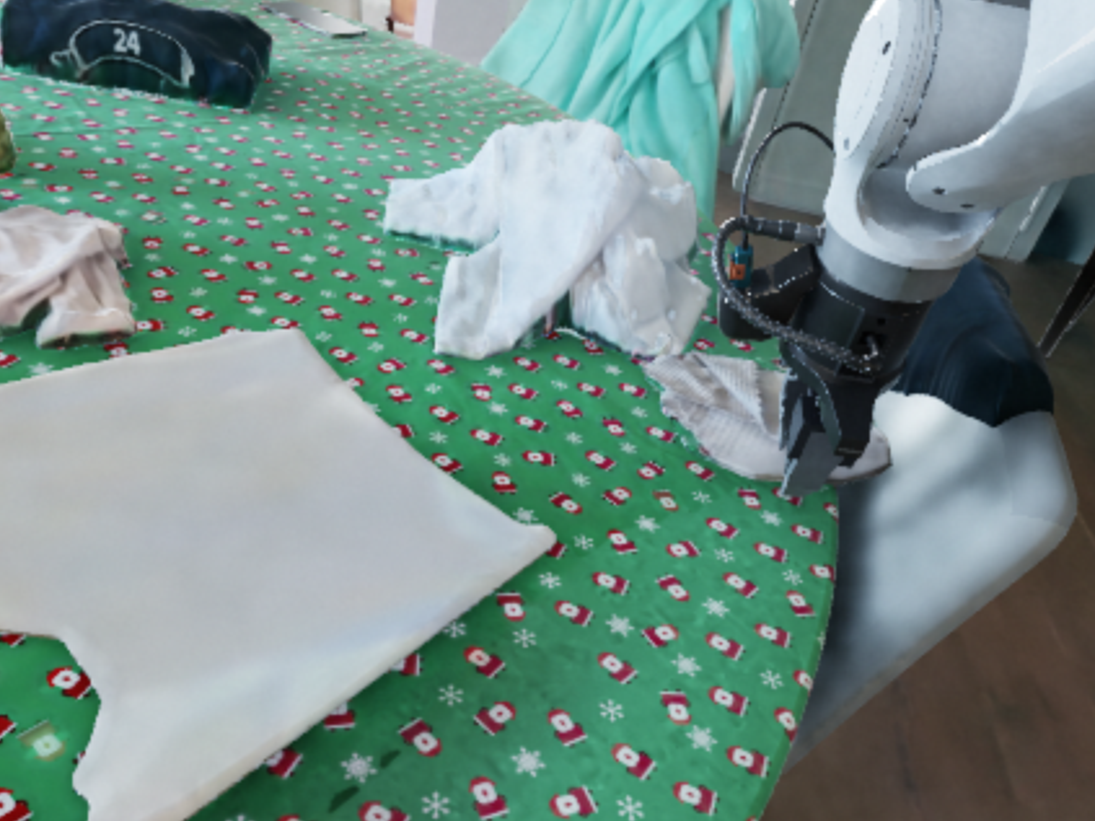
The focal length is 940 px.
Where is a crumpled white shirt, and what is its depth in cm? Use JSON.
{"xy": [588, 224], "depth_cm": 73.0}
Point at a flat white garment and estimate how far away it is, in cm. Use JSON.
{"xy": [216, 609], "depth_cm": 45.4}
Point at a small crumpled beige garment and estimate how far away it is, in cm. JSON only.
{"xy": [81, 265], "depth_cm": 64.9}
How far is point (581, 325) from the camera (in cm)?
74.7
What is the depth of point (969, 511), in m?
0.541
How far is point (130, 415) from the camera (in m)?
0.558
